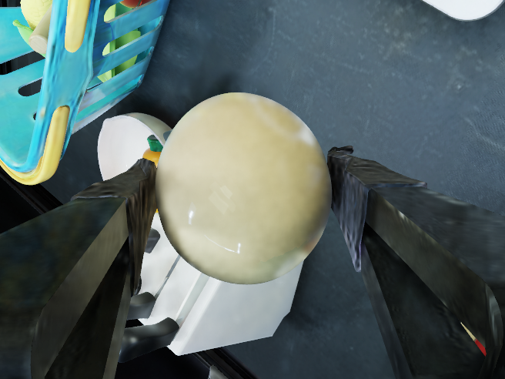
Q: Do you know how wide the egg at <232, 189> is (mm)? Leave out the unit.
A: 42
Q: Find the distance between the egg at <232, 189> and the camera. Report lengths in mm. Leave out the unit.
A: 118
